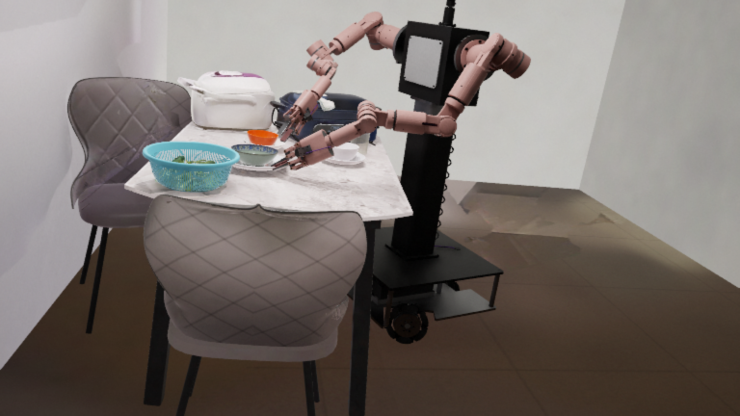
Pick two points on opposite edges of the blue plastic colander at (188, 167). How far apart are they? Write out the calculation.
Real span ≈ 21.7 cm
Endpoints: (151, 167), (232, 167)
Span in pixels = 232 - 151 = 81 px
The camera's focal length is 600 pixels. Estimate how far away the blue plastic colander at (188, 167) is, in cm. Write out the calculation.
Depth = focal length · real span / span in pixels = 600 · 21.7 / 81 = 160.7 cm
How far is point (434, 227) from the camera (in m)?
2.50
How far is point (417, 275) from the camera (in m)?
2.35
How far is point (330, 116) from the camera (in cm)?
241.3
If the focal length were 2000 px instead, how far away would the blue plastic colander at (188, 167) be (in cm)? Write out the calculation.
Depth = focal length · real span / span in pixels = 2000 · 21.7 / 81 = 535.8 cm
